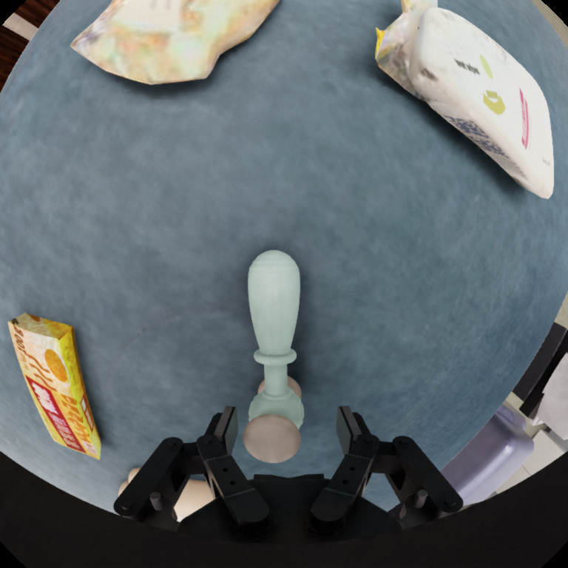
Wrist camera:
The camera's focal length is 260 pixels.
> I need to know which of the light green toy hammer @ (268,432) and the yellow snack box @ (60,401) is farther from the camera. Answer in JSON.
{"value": "yellow snack box"}
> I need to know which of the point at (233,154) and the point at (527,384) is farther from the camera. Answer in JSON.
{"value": "point at (527,384)"}
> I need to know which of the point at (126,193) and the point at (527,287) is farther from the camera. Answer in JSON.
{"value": "point at (527,287)"}
